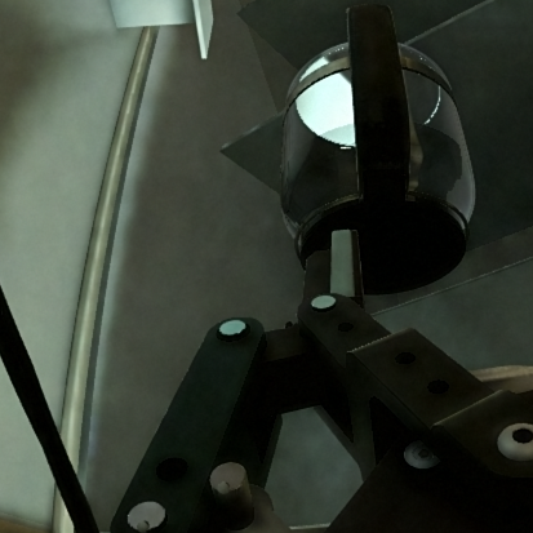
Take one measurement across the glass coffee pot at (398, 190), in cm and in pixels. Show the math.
True size ≈ 13.3 cm
Edges: (281, 149), (466, 149)
Apparent size = 466 − 281 = 185 px
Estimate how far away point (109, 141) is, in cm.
44.9
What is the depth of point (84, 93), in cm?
39.1
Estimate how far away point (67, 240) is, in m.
0.360
